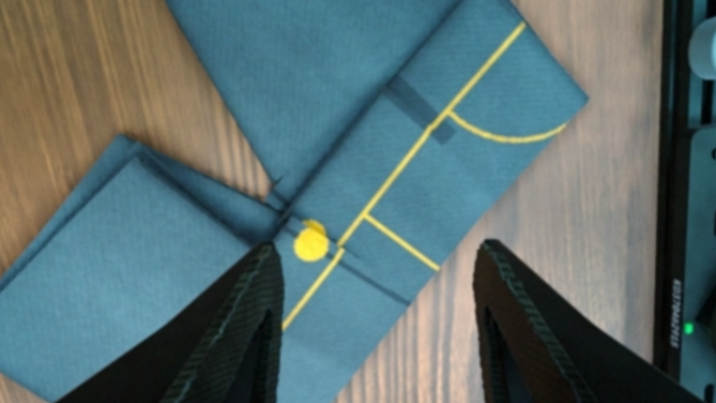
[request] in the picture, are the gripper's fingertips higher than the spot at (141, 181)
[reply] No.
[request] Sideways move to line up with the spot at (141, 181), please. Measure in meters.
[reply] Left by 0.102m.
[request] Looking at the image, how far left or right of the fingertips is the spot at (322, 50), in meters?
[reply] Left by 0.026m.
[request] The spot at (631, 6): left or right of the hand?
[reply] Right.
